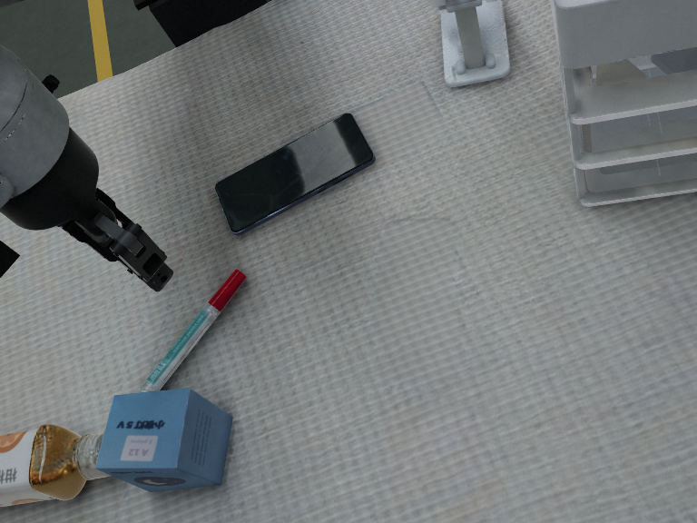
[request] what depth is the black smartphone at (x=248, y=193) at
[reply] 82.5 cm.
[request] What is the depth value of the blue box at (x=187, y=454)?
[reply] 63.6 cm.
[request] Between the white phone stand at (x=483, y=60) and the spot at (x=628, y=376), what's closest to the camera?
[reply] The spot at (x=628, y=376).
[request] Camera-to-tea bottle at (x=22, y=473) range?
[reply] 69.2 cm.
[request] Which sits closer to the camera, the spot at (x=603, y=431) or the spot at (x=342, y=328), in this frame?
[reply] The spot at (x=603, y=431).
[request] What is the depth value of the spot at (x=397, y=320)?
[reply] 71.3 cm.
[request] What is the distance between the camera and the spot at (x=52, y=350)?
[reply] 81.9 cm.
[request] Could you work out the distance between the blue box at (x=187, y=454) and the black smartphone at (x=248, y=193)?
[reply] 29.5 cm.
